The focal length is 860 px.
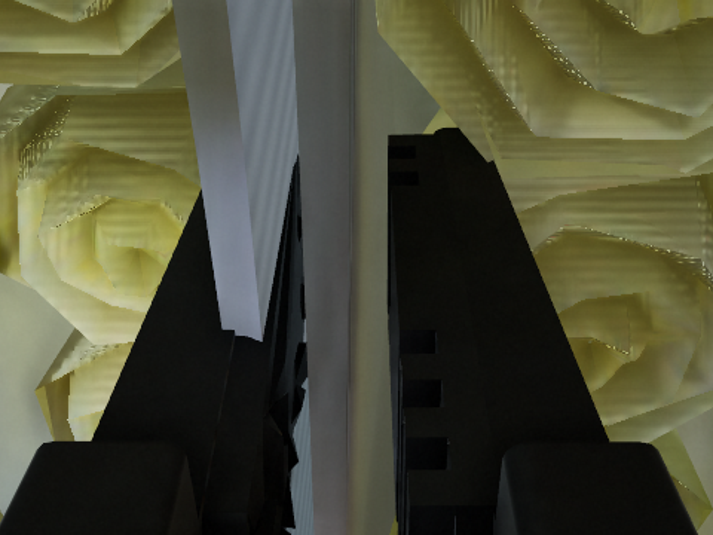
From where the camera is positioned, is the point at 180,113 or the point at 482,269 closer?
the point at 482,269

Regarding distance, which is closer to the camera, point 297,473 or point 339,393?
point 339,393

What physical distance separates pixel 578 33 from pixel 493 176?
0.038 feet

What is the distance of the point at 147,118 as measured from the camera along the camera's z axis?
79mm

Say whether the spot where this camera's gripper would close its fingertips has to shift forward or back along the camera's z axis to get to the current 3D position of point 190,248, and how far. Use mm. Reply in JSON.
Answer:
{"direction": "back", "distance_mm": 17}

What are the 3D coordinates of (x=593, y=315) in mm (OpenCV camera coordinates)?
(20, 4, 74)

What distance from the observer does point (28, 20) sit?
0.068 meters

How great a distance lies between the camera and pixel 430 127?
0.293 feet

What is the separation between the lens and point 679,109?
0.056 m

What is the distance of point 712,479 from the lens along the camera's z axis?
4.01 inches

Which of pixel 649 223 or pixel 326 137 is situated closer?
pixel 326 137

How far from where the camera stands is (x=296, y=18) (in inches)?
1.31

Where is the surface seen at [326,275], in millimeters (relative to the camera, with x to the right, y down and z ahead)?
(-2, 0, 43)

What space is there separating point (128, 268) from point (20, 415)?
0.108 feet

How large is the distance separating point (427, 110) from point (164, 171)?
0.203 metres

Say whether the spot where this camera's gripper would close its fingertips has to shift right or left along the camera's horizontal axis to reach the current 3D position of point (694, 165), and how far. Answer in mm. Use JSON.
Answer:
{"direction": "right", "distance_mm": 25}

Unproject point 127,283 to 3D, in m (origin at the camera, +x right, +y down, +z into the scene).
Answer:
(-0.023, 0.002, 0.085)

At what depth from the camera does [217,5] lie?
34mm

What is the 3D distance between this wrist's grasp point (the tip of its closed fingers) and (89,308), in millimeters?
36

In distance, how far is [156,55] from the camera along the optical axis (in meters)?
0.071

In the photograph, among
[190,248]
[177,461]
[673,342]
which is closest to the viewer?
[177,461]

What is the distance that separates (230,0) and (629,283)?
0.047 metres

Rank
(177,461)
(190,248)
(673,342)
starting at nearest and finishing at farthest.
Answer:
1. (177,461)
2. (190,248)
3. (673,342)

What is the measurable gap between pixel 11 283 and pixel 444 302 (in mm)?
69

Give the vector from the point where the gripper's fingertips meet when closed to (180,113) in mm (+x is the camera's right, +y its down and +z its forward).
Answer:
(-16, -10, 7)

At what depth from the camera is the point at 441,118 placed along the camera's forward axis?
9.0cm

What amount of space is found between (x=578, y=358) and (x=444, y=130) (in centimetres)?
2.4
